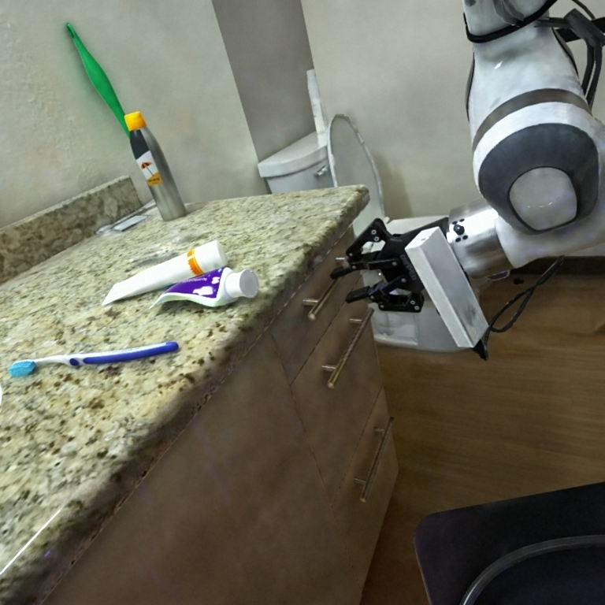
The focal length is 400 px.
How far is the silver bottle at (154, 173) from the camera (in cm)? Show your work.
True size ≈ 5.0 cm
Opposite edges: (144, 178), (169, 167)
Apparent size = √((169 − 144)² + (178 − 167)²) = 27 px
Depth = focal length × true size / apparent size = 400 × 5.0 / 27 = 74.1 cm
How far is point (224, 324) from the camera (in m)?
0.395
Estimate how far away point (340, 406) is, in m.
0.691
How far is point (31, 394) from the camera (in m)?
0.373
